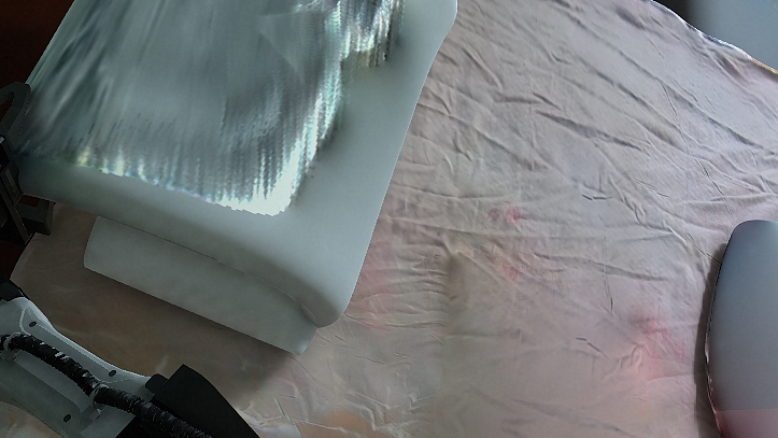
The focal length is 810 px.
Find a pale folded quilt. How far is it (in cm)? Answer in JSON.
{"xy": [252, 88], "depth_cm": 74.6}
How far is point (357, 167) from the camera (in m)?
0.785
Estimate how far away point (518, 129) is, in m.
1.071
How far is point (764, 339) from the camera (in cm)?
107.8
